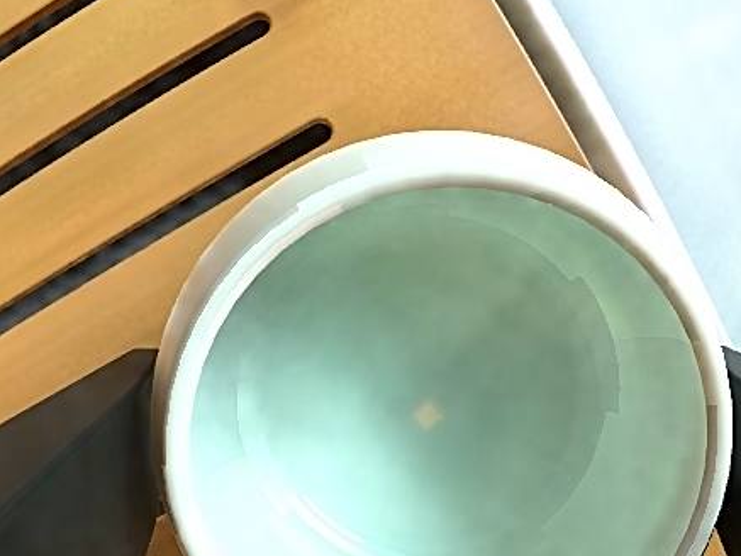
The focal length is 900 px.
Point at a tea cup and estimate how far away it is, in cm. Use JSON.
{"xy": [448, 528], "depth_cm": 12.0}
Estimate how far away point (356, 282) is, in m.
0.12
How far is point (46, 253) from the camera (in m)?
0.14
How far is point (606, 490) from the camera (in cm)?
11.5
